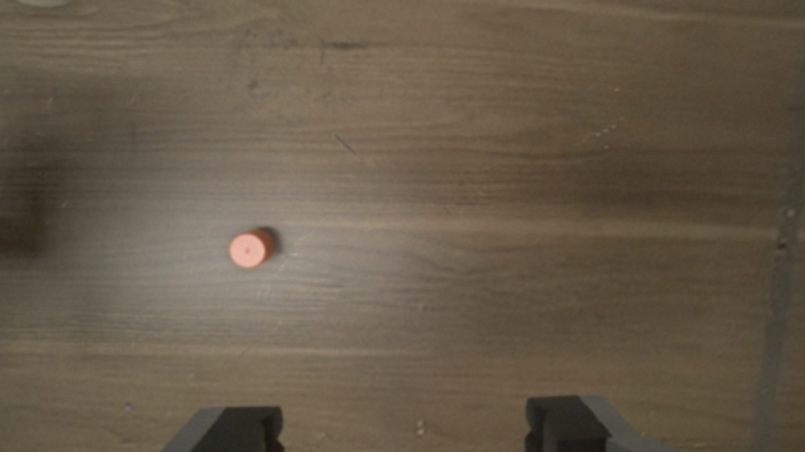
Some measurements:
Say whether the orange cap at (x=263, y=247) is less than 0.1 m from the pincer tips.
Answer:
no
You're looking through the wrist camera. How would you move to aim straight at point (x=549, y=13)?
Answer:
0.114 m right, then 0.181 m up
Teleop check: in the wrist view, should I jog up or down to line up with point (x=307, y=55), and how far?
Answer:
0.147 m up
